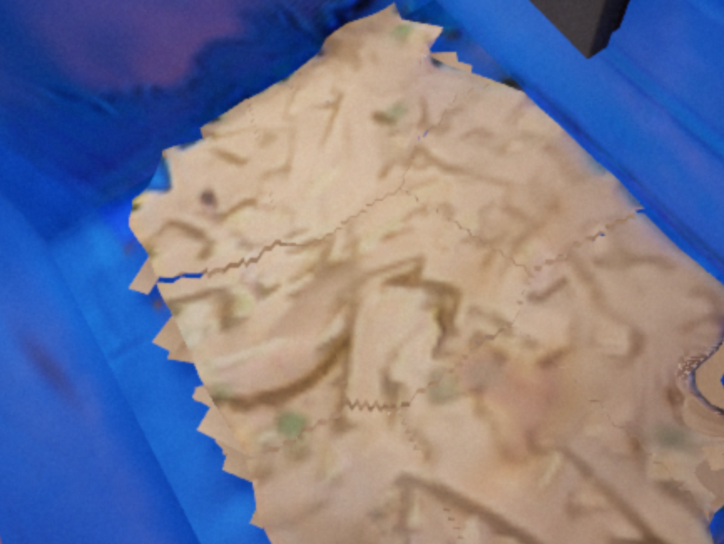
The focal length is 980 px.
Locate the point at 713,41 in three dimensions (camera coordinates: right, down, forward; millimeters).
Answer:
(42, -27, 115)

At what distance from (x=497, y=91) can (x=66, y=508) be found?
10.0 centimetres

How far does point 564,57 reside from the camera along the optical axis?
15.3cm

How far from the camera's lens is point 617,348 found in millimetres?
140

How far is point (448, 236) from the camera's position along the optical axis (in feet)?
0.503

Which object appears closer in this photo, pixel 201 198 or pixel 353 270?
pixel 353 270

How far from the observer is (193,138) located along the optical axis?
189 mm

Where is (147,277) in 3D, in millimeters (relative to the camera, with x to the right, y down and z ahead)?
(-38, 1, 172)

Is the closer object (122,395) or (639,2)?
(639,2)

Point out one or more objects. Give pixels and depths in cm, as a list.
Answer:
- tan crumpled material (435, 277): 14.9 cm

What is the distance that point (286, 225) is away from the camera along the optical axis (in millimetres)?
166

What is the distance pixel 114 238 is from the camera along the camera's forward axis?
18.4cm

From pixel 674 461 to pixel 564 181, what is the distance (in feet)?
0.153

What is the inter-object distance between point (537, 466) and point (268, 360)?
1.70 inches

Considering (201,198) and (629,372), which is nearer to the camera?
(629,372)

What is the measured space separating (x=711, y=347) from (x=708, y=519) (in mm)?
23

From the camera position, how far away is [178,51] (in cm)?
17.4

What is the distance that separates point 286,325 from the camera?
153 mm
